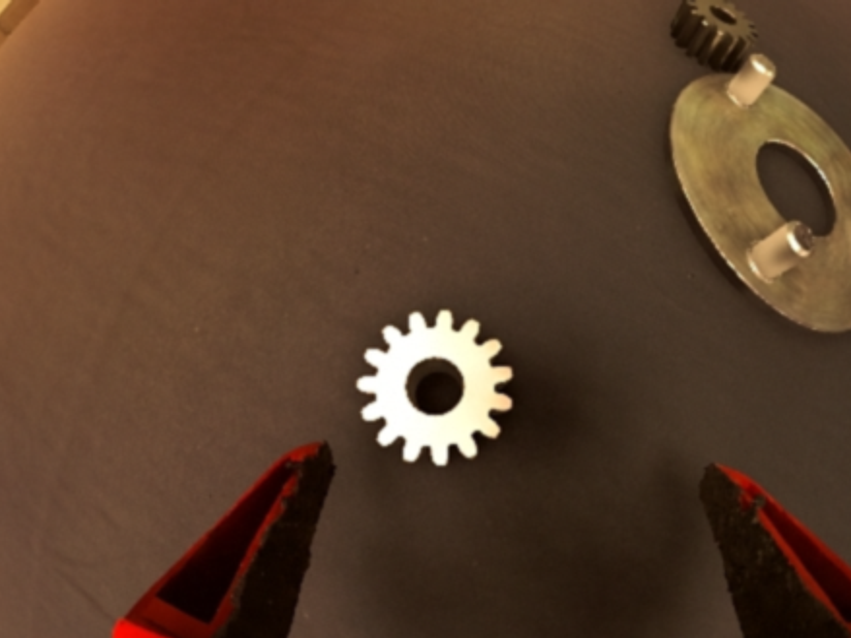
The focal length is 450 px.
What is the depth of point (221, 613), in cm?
4.9
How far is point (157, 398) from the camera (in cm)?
13.8
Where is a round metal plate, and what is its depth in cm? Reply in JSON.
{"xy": [850, 270], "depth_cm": 14.8}
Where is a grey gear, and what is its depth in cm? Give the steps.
Position in the image: (473, 381)
Edge pixels: (428, 328), (445, 463)
Size in pixels = sqrt((445 - 428)^2 + (463 - 328)^2) = 136 px
Physical size ≈ 3.6 cm
Distance from the camera = focal length * physical size / size in pixels = 450 * 3.6 / 136 = 11.9 cm
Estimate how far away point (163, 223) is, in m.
0.148
